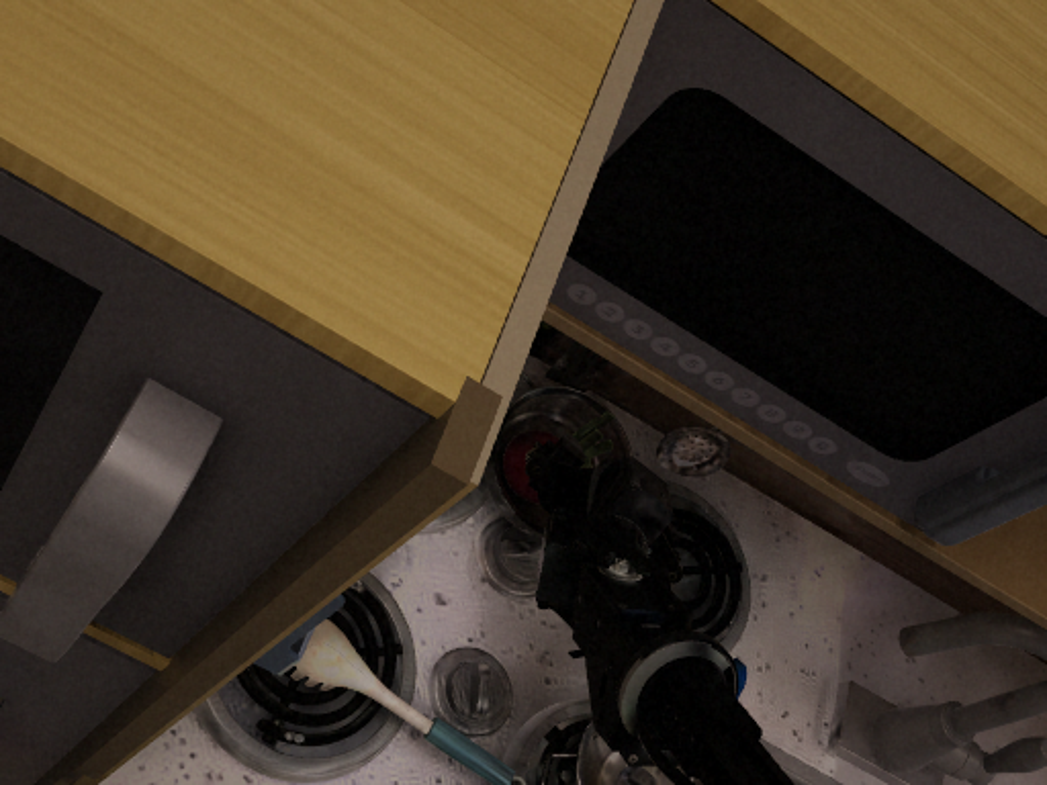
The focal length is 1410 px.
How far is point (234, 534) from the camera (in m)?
0.471
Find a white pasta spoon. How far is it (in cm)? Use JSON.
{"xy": [346, 665], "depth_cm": 77.3}
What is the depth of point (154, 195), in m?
0.351
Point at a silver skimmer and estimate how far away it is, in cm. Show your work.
Location: (665, 448)
Edge pixels: (656, 450), (730, 450)
Size in pixels = 730 - 656 = 74 px
Real size ≈ 4.7 cm
Distance = focal length * real size / size in pixels = 1410 * 4.7 / 74 = 89.6 cm
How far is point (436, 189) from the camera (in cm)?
39.6
